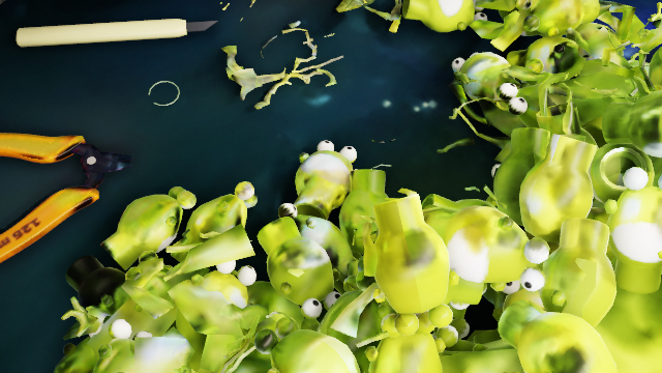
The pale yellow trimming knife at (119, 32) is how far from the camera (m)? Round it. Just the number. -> 0.49
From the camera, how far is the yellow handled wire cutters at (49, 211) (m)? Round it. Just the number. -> 0.43
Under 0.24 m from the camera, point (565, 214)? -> No
